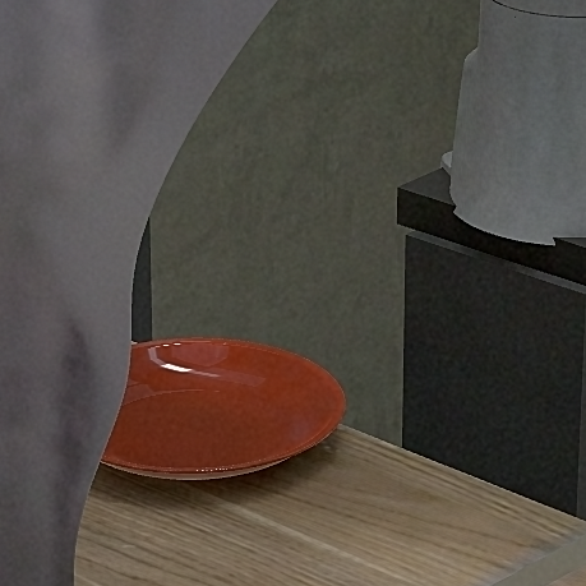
**Question:** Camera-to-red plate located at [165, 401] range? Reply in plain English.
**Answer:** The photo places the red plate located at [165, 401] at a depth of 1.70 m.

**Question:** Camera-to-point at [363, 462] range? Reply in plain English.
**Answer:** The photo places the point at [363, 462] at a depth of 1.64 m.

**Question:** Camera-to-point at [247, 340] range? Reply in plain English.
**Answer:** The photo places the point at [247, 340] at a depth of 3.30 m.

**Question:** Camera-to-point at [494, 144] range? Reply in plain English.
**Answer:** The photo places the point at [494, 144] at a depth of 1.87 m.

**Question:** Camera-to-point at [559, 61] range? Reply in plain English.
**Answer:** The photo places the point at [559, 61] at a depth of 1.84 m.

